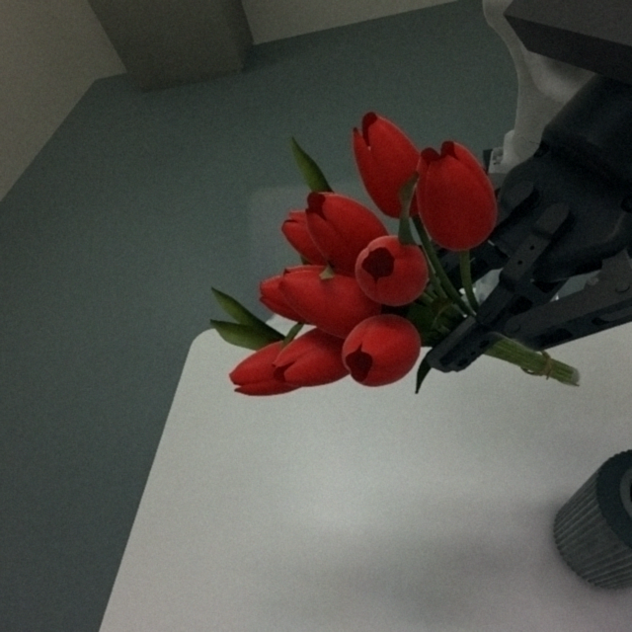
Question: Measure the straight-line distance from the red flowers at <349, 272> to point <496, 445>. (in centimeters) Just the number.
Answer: 47

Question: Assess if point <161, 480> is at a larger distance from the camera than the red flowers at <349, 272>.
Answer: yes

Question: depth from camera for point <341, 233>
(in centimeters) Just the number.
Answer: 20

